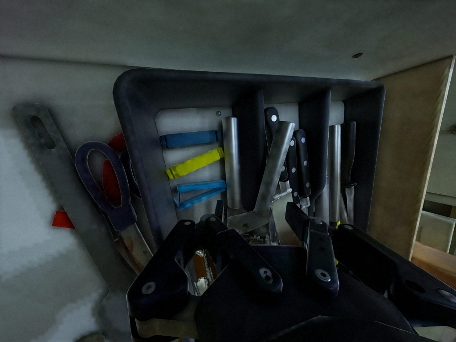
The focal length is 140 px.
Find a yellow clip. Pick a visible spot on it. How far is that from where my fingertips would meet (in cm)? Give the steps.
Where the fingertips would meet: pixel (253, 206), depth: about 16.5 cm
Yellow clip: pixel (186, 168), depth: about 15.1 cm
Ahead = object depth - fingertip depth = 15.1 - 16.5 = -1.4 cm
Right of the fingertips: about -7.3 cm
Down from the fingertips: about -4.3 cm
Total distance = sqrt(ahead^2 + right^2 + down^2) = sqrt((-1.4)^2 + (-7.3)^2 + (-4.3)^2) = 8.6 cm
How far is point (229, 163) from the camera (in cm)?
15.9
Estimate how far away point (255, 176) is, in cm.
16.3
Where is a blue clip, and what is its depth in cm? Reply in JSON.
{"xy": [201, 185], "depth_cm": 15.9}
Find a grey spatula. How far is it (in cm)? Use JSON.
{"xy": [67, 194], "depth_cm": 11.9}
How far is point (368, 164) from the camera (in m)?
0.244
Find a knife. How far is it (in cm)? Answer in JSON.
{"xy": [301, 166], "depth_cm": 20.8}
